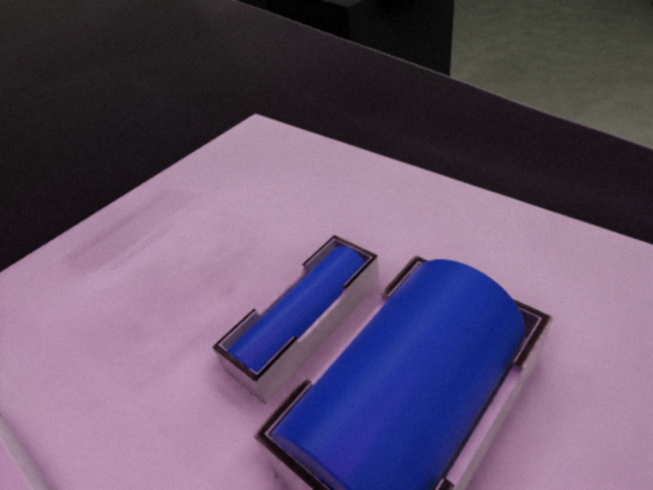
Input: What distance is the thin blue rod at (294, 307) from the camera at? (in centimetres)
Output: 13.1 centimeters from the camera.
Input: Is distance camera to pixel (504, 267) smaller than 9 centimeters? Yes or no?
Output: No
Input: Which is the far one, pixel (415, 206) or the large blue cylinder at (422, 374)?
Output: Pixel (415, 206) lies farther out.
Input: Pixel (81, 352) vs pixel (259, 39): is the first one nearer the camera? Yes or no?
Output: Yes
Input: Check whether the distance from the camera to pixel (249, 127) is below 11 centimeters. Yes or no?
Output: No
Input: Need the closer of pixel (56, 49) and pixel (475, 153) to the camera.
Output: Pixel (475, 153) is closer.
